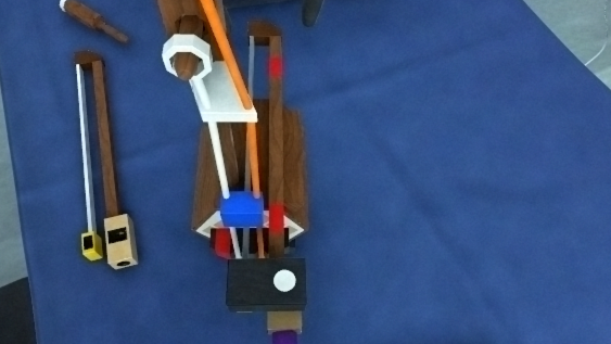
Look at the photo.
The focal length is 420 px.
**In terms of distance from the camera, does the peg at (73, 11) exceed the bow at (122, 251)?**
Yes.

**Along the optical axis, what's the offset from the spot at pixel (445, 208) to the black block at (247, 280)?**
-160 millimeters.

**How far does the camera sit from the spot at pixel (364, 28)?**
475 millimeters.

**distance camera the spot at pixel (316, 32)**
469 millimeters.

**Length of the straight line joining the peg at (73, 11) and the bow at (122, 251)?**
285 millimeters.

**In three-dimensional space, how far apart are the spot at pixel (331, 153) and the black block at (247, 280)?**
203 millimeters.

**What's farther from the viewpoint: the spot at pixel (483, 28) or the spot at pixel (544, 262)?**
The spot at pixel (483, 28).

